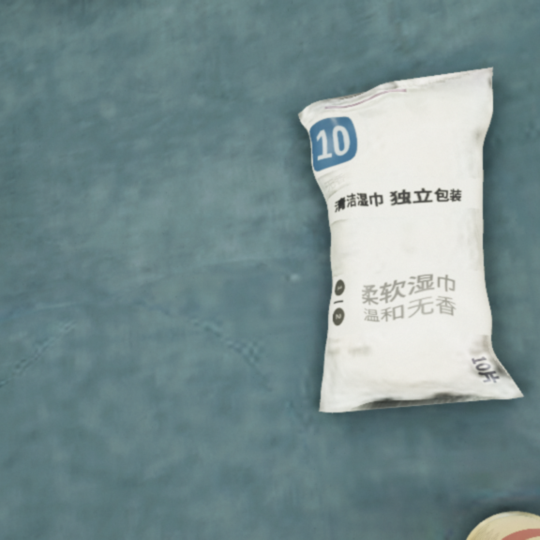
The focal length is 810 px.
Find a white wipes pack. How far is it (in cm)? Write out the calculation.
Location: (398, 200)
Edge pixels: (391, 81), (421, 404)
Span in the image = sqrt((421 - 391)^2 + (404 - 81)^2) = 324 px
Physical span: about 19.6 cm
Depth = focal length * physical span / span in the image = 810 * 19.6 / 324 = 49.0 cm
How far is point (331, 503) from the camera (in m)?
0.47
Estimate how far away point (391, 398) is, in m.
0.47
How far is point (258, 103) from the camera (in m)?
0.54
